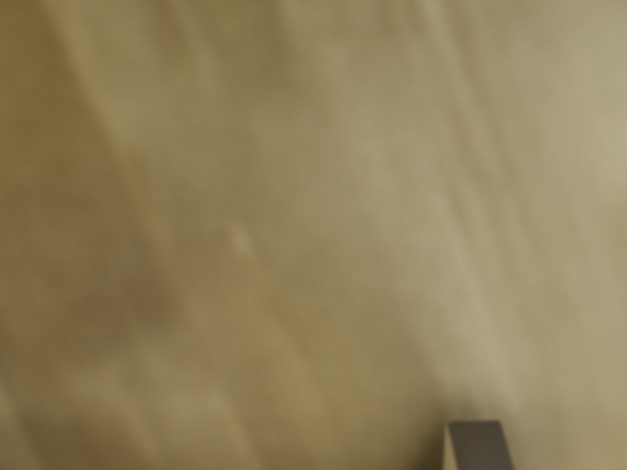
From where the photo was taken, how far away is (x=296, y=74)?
0.638ft

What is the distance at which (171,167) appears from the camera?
0.197 metres

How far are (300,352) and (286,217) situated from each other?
19 millimetres

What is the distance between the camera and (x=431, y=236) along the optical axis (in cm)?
20.3

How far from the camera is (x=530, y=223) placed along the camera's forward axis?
0.666ft

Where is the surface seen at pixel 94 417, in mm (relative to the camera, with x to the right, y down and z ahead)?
(-29, 24, 208)

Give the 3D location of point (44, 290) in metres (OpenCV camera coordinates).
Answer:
(-0.035, 0.007, 0.202)

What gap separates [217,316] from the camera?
0.205 metres

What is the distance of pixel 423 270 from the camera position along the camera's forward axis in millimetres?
204

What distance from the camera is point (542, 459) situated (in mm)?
215

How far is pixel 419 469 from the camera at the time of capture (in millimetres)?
214

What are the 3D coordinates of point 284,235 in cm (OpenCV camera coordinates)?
(-0.4, 0.0, 20.1)

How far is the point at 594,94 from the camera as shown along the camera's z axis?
0.198 m
